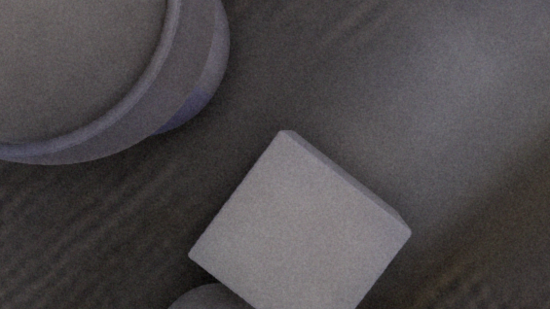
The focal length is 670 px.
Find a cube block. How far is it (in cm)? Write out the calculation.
Pixel: (293, 203)
Endpoints: (234, 189), (368, 291)
Apparent size = √((368 − 234)² + (291 − 189)²) = 168 px
Physical size ≈ 3.0 cm
Distance from the camera = focal length × physical size ÷ apparent size = 670 × 3.0 ÷ 168 = 12.0 cm
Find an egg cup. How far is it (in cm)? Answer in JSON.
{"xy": [182, 92], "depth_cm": 10.2}
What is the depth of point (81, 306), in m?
0.150
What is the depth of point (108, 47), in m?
0.082
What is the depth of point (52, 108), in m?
0.083
